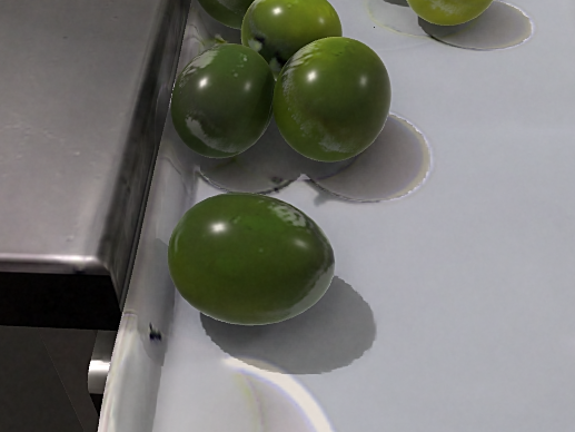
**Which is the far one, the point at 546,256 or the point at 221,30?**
Probably the point at 221,30.

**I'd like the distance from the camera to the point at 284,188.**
I'd estimate 312 mm.

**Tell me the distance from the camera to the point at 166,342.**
I'd estimate 259 mm.

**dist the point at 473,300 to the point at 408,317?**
About 26 mm.

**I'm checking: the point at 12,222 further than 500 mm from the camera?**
Nope

